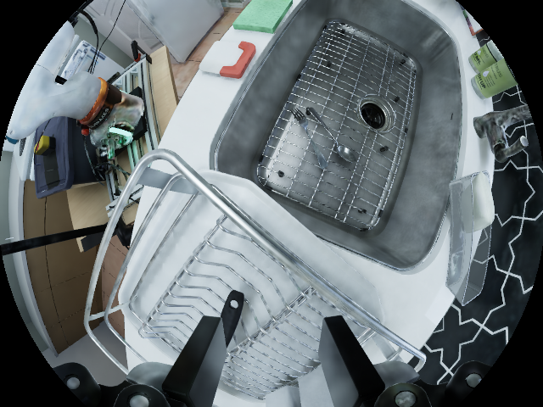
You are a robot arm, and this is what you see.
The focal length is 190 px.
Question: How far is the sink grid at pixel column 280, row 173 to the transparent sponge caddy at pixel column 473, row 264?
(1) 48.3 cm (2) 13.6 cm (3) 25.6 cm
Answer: 1

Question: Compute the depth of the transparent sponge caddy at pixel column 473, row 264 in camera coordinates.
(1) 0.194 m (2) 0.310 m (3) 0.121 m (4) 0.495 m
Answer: 1

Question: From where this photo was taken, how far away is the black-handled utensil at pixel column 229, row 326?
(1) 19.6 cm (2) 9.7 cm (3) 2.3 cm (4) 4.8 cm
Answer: 1

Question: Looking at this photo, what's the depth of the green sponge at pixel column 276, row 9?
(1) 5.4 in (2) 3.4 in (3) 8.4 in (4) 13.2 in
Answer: 3

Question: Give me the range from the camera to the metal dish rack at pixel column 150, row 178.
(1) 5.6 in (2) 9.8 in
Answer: 1

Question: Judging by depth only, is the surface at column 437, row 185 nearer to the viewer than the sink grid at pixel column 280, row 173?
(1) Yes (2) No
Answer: 1

